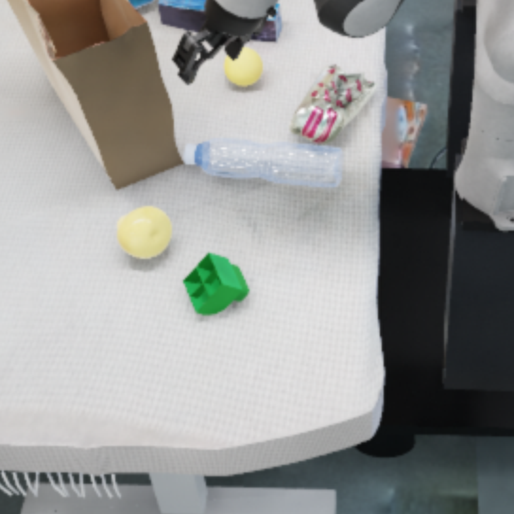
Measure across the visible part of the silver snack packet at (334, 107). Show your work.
True span ~ 8.0 cm
Opposite edges: (309, 90), (351, 119)
Apparent span = sqrt((351 - 309)**2 + (119 - 90)**2) = 51 px
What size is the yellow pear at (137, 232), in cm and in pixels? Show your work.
True span ~ 7.3 cm
Opposite edges: (117, 232), (171, 232)
Apparent span = 171 - 117 = 54 px
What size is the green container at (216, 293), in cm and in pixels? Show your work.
True span ~ 7.5 cm
Opposite edges: (189, 294), (239, 269)
Apparent span = sqrt((239 - 189)**2 + (294 - 269)**2) = 56 px
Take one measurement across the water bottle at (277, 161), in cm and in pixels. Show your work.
True span ~ 22.1 cm
Opposite edges: (194, 153), (341, 168)
Apparent span = sqrt((341 - 194)**2 + (168 - 153)**2) = 148 px
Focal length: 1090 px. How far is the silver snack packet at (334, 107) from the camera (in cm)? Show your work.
Distance from the camera = focal length * true span / apparent span = 1090 * 8.0 / 51 = 171.0 cm
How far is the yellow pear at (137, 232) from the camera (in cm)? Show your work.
Distance from the camera = focal length * true span / apparent span = 1090 * 7.3 / 54 = 147.4 cm
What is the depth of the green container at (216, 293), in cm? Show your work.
Distance from the camera = focal length * true span / apparent span = 1090 * 7.5 / 56 = 146.0 cm
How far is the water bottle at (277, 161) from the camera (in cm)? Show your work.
Distance from the camera = focal length * true span / apparent span = 1090 * 22.1 / 148 = 162.8 cm
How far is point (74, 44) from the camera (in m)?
1.755
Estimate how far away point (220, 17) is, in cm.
133.7
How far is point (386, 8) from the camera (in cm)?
125.0
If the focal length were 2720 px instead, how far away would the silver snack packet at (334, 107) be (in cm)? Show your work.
Distance from the camera = focal length * true span / apparent span = 2720 * 8.0 / 51 = 426.7 cm
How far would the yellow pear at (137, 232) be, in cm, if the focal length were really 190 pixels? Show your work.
Distance from the camera = focal length * true span / apparent span = 190 * 7.3 / 54 = 25.7 cm
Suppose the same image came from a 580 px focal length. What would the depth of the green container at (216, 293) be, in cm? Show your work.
Distance from the camera = focal length * true span / apparent span = 580 * 7.5 / 56 = 77.7 cm
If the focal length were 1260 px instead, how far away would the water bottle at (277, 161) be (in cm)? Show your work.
Distance from the camera = focal length * true span / apparent span = 1260 * 22.1 / 148 = 188.1 cm
